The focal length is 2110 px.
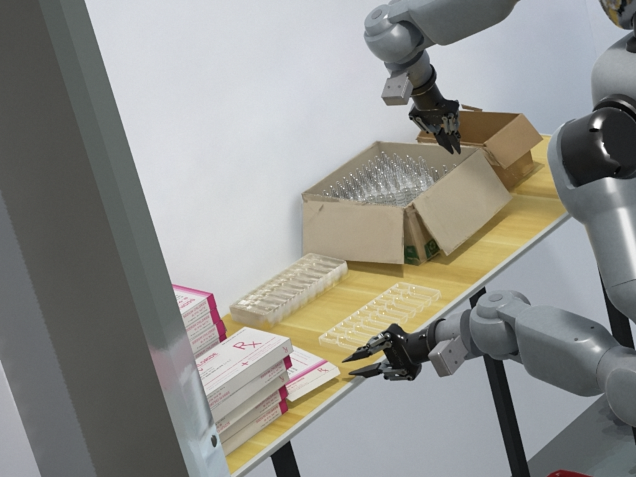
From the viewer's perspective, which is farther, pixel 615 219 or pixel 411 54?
pixel 411 54

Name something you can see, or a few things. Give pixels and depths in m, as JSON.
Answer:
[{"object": "clear plastic vial tray", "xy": [376, 314], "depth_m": 3.536}, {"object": "stacked medication box", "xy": [235, 401], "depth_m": 3.229}]

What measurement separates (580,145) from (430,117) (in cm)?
82.6

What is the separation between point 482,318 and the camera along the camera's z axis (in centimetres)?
316.8

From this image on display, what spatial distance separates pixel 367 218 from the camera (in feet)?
12.165

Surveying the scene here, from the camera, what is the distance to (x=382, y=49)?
355.3 cm

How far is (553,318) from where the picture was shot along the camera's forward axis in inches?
121.08

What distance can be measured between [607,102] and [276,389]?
28.34 inches

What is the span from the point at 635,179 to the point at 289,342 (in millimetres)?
662

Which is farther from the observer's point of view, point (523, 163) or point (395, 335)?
point (523, 163)

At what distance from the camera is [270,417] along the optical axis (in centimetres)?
331.2

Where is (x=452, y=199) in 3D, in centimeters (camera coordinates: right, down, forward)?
(23.5, -6.8, 369.6)

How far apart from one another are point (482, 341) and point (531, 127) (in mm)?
823

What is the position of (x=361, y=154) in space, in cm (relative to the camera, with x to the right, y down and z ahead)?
(8.1, -15.6, 393.8)

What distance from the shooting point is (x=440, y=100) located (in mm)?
3675

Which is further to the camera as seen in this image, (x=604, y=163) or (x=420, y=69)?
(x=420, y=69)

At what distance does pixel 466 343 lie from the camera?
126.12 inches

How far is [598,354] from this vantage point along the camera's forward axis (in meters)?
2.989
